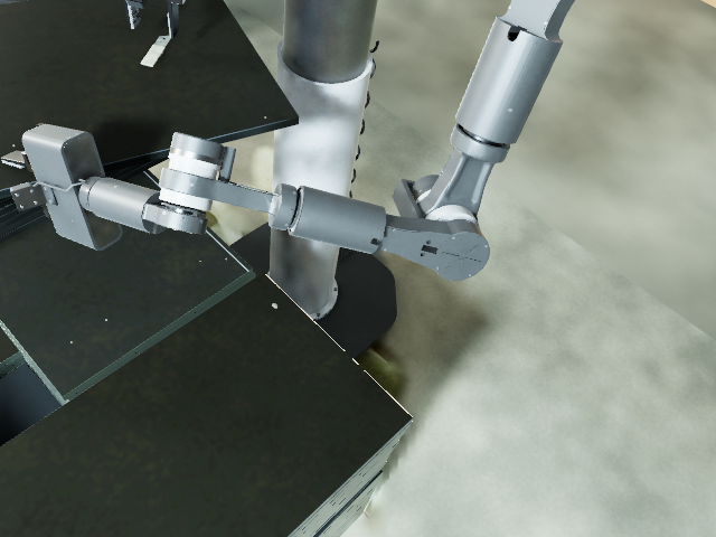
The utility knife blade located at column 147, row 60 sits 0.97 meters from the camera.
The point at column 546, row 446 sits 1.68 meters from the camera.
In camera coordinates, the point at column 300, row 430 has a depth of 1.00 meters.
